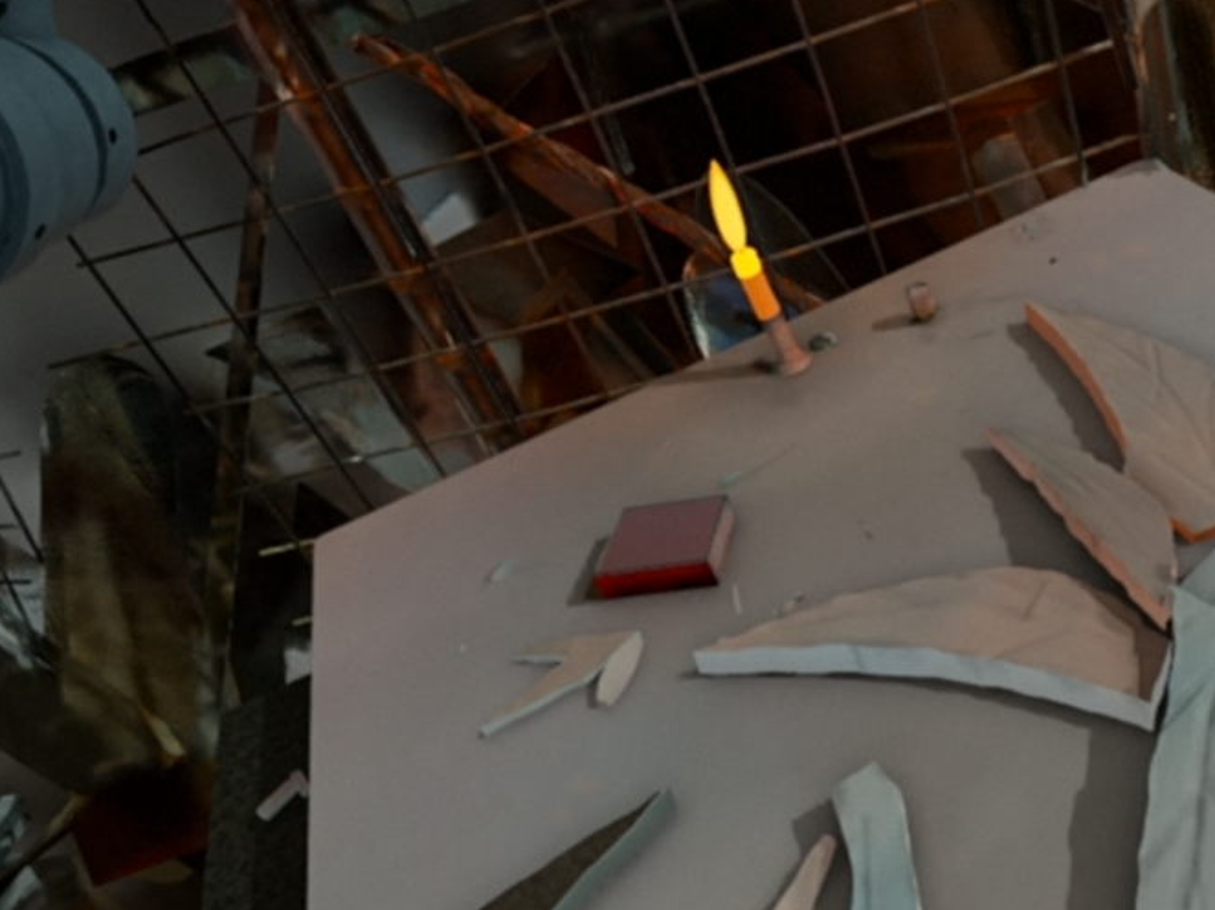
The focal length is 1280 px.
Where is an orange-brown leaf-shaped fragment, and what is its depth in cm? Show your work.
Pixel: (1204, 468)
Endpoints: (1110, 430), (1207, 365)
Size in pixels = sqrt((1207 - 1110)^2 + (430 - 365)^2) = 117 px
Physical size: about 4.6 cm
Depth = focal length * physical size / size in pixels = 1280 * 4.6 / 117 = 50.3 cm
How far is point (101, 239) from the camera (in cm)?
104.3
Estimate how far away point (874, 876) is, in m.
0.362
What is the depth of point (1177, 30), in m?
0.625
